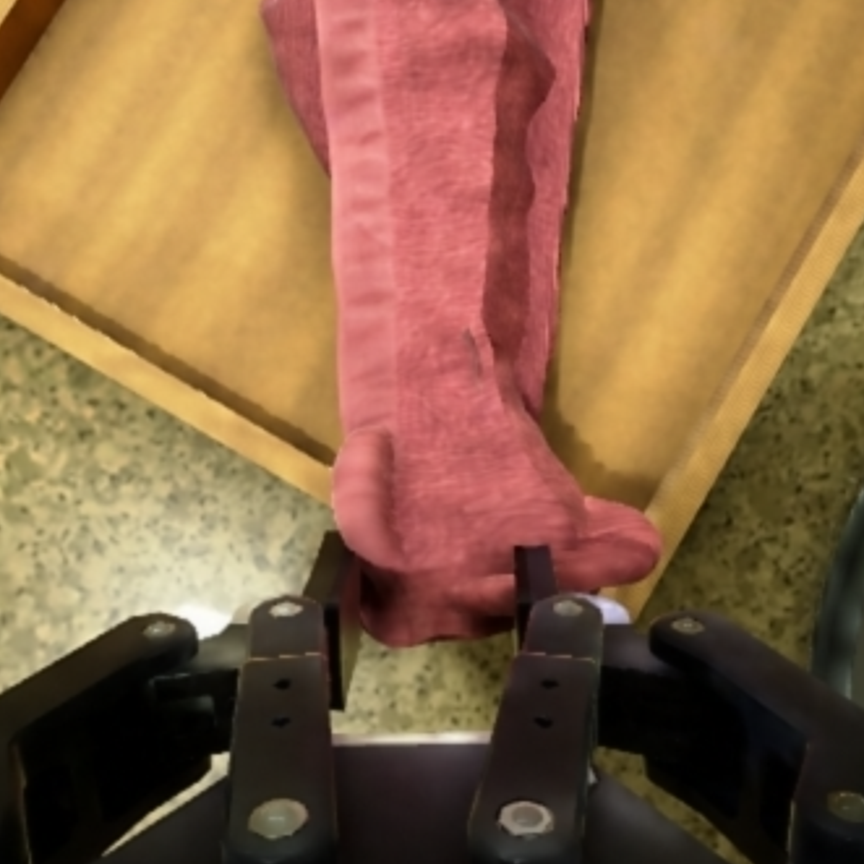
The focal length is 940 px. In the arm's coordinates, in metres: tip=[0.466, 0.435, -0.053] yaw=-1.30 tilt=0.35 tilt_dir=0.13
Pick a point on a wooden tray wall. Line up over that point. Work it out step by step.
Wooden tray wall: at (713, 447)
Spot straight below the gripper: (436, 561)
Gap right in the image ≈ 0.070 m
Gap up in the image ≈ 0.029 m
Image right, in the arm's axes = (cos(yaw), sin(yaw)) = (cos(-1.30), sin(-1.30)) = (0.267, -0.964)
Image up, in the arm's axes = (-sin(yaw), cos(yaw)) = (0.964, 0.267)
Move = gap right × image right + gap up × image up = 0.070 × (0.267, -0.964) + 0.029 × (0.964, 0.267) = (0.047, -0.060) m
Target = tip + move = (0.466, 0.435) + (0.047, -0.060) = (0.513, 0.375) m
Length of the move = √(0.047² + (-0.060)²) = 0.076 m
Lined up before the move (within 0.02 m)? 0.076 ≥ 0.02, so no
